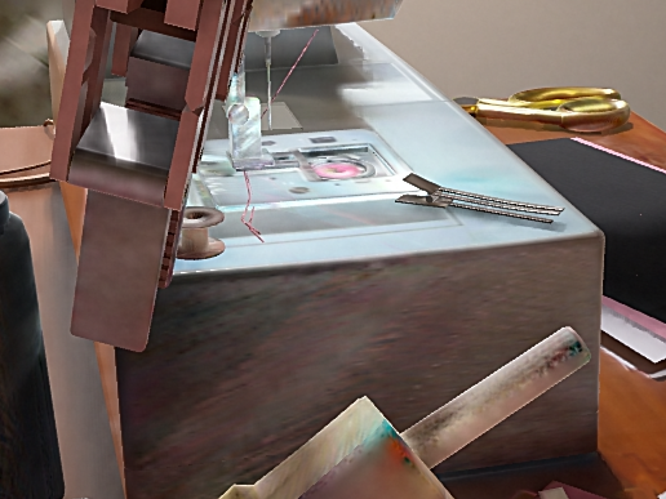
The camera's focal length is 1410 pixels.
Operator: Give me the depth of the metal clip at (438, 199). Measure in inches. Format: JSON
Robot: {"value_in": 19.9}
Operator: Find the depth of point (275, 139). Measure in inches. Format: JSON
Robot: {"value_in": 22.5}
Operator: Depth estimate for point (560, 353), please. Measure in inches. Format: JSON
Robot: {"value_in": 12.7}
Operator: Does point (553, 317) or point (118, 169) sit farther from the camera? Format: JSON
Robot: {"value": "point (553, 317)"}
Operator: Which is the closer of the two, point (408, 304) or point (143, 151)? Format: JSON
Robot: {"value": "point (143, 151)"}
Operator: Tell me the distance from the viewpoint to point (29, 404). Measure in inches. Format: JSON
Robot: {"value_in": 17.3}
